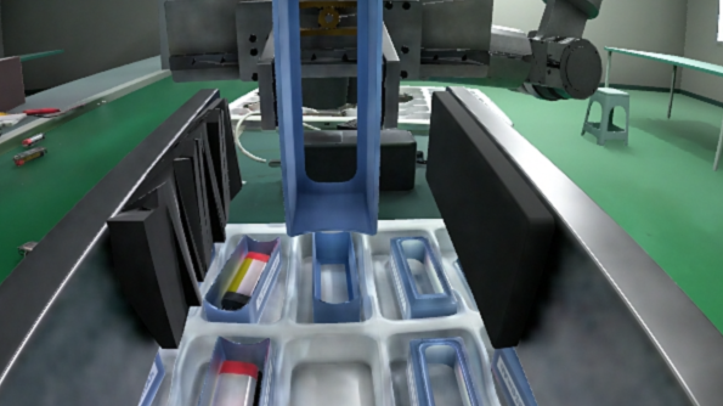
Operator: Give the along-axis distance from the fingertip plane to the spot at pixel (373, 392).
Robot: 2 in
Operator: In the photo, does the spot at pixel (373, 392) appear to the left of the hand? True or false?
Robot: false
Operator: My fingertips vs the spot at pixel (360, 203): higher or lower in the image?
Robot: higher
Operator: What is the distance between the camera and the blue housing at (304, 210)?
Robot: 5 in
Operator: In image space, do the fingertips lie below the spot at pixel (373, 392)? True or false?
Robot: false
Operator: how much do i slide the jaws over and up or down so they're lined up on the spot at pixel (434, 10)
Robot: right 2 in; up 1 in
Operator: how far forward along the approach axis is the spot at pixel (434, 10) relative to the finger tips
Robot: 5 in
